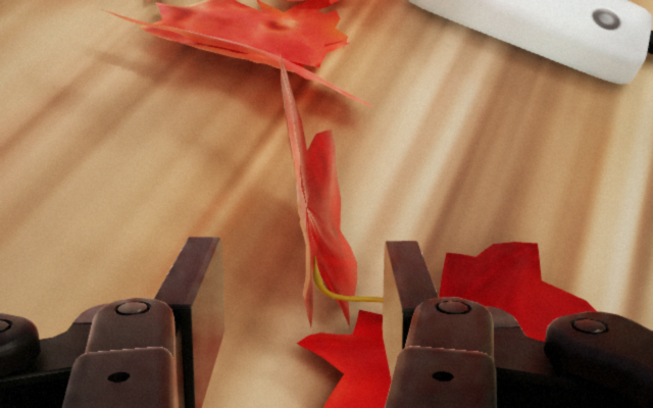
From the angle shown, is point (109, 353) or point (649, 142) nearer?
point (109, 353)

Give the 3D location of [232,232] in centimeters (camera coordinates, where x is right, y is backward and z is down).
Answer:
(-4.3, -35.6, 1.3)

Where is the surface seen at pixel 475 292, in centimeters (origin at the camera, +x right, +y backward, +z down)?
(6.3, -32.7, 3.7)

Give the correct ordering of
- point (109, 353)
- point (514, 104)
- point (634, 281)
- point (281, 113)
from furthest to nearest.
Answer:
point (514, 104), point (281, 113), point (634, 281), point (109, 353)

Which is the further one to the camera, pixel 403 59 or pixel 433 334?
pixel 403 59

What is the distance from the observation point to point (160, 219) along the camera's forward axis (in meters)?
0.353

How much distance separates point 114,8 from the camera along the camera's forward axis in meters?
0.446

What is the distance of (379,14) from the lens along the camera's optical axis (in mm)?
492

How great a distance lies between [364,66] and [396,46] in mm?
32

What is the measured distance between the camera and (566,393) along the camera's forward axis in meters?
0.107

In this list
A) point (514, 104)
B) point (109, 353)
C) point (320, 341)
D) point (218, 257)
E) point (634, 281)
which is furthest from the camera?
point (514, 104)

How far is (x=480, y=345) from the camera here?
0.341 ft

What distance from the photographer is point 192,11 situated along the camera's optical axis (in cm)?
44.2

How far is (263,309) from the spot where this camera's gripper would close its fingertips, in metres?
0.172

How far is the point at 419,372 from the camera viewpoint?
8.8 centimetres

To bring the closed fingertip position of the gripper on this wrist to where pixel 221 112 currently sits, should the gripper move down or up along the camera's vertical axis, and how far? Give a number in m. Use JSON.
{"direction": "up", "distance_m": 0.064}

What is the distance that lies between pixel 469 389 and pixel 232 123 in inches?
13.00

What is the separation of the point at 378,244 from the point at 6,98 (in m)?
0.196

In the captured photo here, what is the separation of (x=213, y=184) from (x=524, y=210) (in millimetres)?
159

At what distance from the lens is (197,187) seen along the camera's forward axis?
370 mm

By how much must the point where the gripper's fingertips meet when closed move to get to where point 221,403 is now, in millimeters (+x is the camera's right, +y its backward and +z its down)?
(-35, -137, 60)

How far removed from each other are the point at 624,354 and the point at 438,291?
255 millimetres

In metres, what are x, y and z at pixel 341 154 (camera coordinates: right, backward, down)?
(0.008, -0.403, -0.026)

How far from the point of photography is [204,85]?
41.8 centimetres

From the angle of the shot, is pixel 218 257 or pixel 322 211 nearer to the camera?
pixel 218 257

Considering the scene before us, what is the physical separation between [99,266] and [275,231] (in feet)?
0.263

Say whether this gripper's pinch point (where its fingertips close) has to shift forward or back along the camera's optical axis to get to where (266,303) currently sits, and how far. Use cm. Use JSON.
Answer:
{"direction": "forward", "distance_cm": 17.1}
